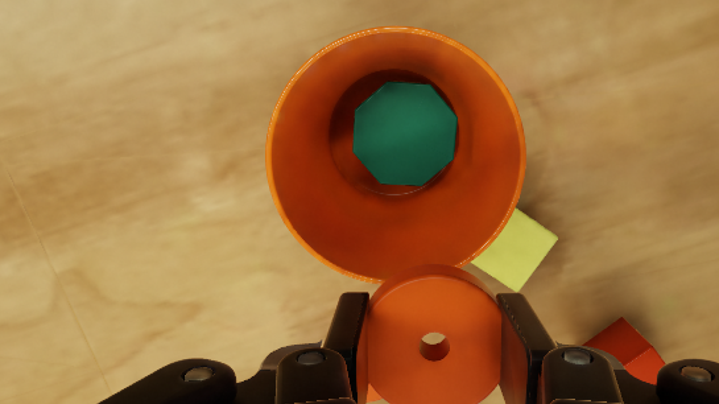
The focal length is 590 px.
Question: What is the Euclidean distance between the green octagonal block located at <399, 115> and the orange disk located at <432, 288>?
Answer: 9.0cm

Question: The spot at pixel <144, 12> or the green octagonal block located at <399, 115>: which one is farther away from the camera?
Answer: The spot at pixel <144, 12>

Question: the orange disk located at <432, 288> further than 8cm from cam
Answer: Yes

